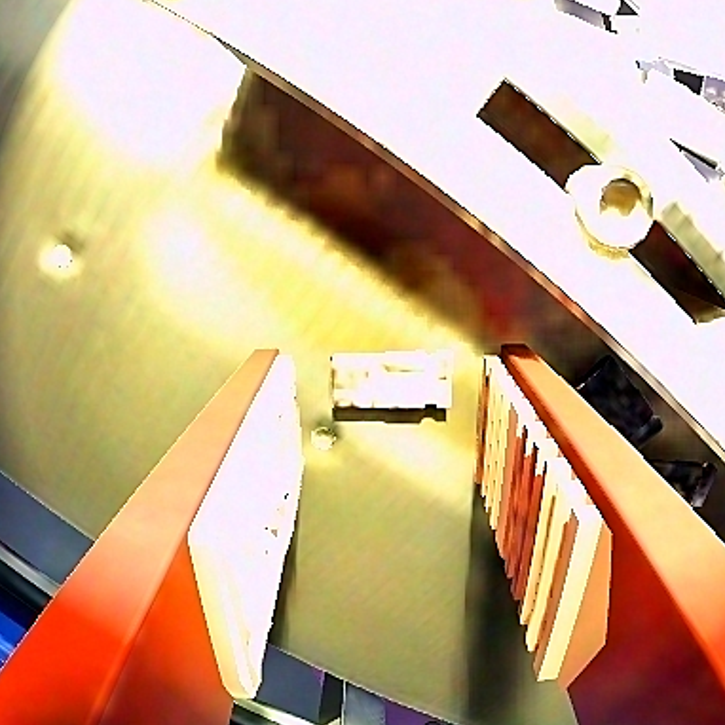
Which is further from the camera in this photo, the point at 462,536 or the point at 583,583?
the point at 462,536

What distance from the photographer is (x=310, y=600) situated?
3.69 inches

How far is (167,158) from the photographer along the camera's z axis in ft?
0.225

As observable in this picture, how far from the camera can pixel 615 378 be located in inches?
2.93

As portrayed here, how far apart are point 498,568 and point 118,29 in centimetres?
10.9

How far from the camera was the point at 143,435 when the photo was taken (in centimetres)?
8.3

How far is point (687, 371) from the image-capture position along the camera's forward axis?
0.059 metres

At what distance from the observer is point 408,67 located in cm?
4.9

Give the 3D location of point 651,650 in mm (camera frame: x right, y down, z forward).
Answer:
(20, 19, 29)

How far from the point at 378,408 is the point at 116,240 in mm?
47

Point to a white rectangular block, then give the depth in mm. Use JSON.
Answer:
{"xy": [380, 382], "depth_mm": 75}

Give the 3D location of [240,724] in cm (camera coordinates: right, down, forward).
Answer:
(-5.8, 17.3, 21.1)

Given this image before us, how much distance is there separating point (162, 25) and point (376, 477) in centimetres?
7.7

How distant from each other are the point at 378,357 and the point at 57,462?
0.061 metres

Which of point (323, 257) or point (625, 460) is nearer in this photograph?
point (625, 460)

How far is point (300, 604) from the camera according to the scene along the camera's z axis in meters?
0.094

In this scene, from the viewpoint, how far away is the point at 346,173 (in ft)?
0.228

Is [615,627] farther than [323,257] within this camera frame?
No
